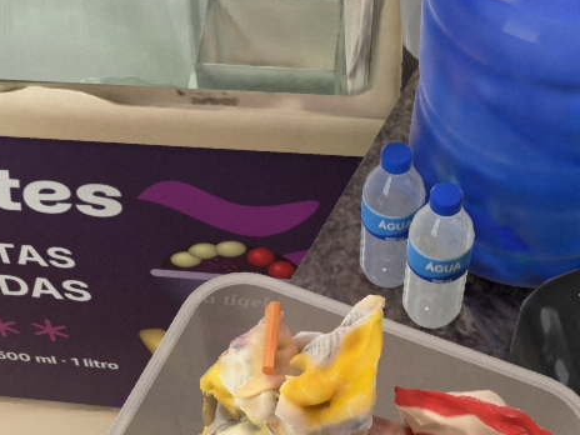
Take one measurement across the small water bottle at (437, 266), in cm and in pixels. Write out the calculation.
True size ≈ 6.0 cm
Opposite edges: (406, 263), (467, 270)
Size in the image = √((467 - 406)² + (270 - 263)²) = 61 px
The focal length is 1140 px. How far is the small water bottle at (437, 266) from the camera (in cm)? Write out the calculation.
Depth = focal length · true size / size in the image = 1140 · 6.0 / 61 = 112.1 cm
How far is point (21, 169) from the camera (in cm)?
162.4
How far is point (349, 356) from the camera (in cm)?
93.0
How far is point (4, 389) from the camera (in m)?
2.169
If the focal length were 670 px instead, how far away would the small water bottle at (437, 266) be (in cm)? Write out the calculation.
Depth = focal length · true size / size in the image = 670 · 6.0 / 61 = 65.9 cm
